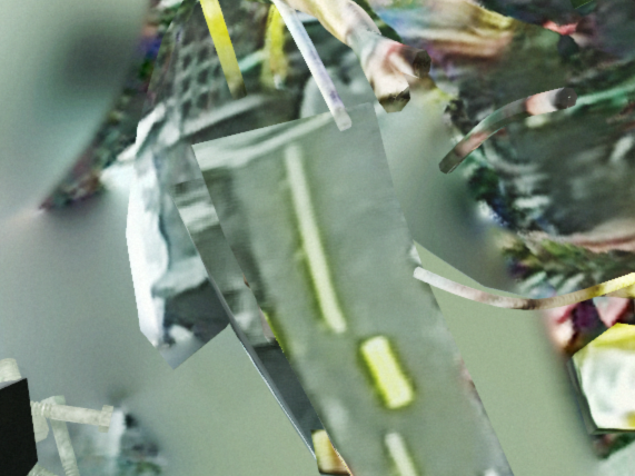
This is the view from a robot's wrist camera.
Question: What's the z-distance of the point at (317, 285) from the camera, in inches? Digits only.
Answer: 9.1

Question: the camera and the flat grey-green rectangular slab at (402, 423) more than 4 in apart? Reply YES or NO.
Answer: YES.

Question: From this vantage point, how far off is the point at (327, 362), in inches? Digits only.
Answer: 9.0

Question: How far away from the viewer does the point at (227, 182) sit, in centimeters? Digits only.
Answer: 24.2

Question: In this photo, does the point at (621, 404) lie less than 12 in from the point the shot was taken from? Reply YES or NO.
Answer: YES.

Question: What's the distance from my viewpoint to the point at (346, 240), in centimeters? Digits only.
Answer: 23.4

